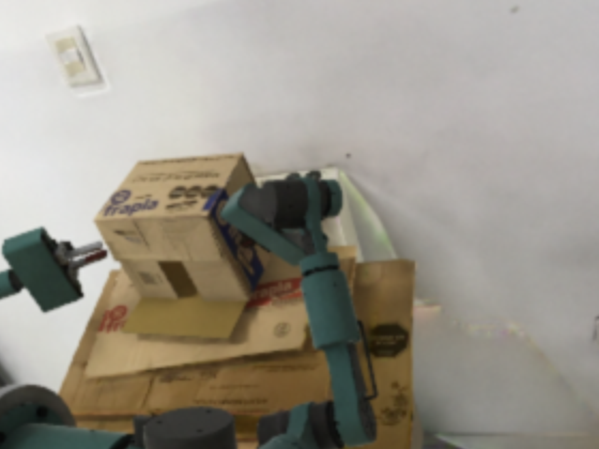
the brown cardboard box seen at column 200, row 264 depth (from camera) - 1.23 metres
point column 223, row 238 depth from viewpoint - 1.20 metres
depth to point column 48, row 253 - 1.23 metres
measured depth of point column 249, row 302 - 1.28 metres
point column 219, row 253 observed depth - 1.20 metres
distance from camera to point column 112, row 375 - 1.26 metres
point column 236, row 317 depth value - 1.24 metres
